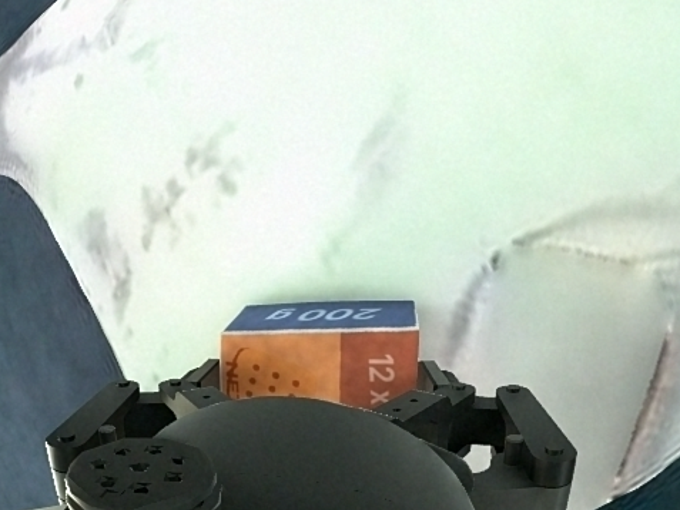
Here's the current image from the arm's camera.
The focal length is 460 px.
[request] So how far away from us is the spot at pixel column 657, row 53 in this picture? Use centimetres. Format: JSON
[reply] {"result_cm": 18.3}
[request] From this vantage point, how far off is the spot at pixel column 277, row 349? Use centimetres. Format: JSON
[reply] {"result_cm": 18.0}
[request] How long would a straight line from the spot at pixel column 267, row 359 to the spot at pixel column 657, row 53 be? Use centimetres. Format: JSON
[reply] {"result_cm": 24.7}
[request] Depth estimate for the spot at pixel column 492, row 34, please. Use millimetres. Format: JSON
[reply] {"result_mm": 198}
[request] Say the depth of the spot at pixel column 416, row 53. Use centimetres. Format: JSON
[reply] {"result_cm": 20.6}
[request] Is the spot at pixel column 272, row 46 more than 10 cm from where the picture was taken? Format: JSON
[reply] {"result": true}
